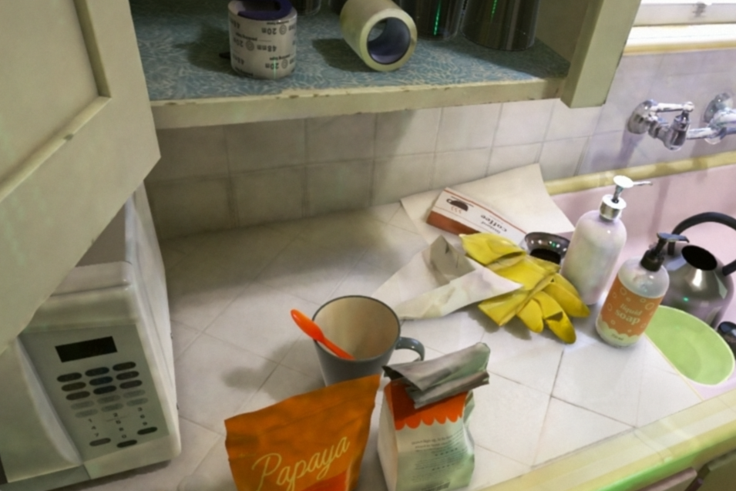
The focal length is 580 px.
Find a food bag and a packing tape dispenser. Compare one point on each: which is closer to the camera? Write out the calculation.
Food bag: pixel (436, 439), depth ~ 55.3 cm
Packing tape dispenser: pixel (249, 20), depth ~ 45.9 cm
Comparison: 45.9 < 55.3
Answer: packing tape dispenser
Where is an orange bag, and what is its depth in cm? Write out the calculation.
Pixel: (297, 460)
Opposite edges: (235, 485), (367, 440)
Apparent size = sqrt((367 - 235)**2 + (485 - 440)**2) = 139 px
Physical size ~ 12.3 cm
Depth = focal length * physical size / apparent size = 580 * 12.3 / 139 = 51.3 cm
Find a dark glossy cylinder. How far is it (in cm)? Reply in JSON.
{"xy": [495, 5], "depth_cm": 60.0}
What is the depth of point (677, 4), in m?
1.075
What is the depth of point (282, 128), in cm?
81.8
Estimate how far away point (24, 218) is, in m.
0.288
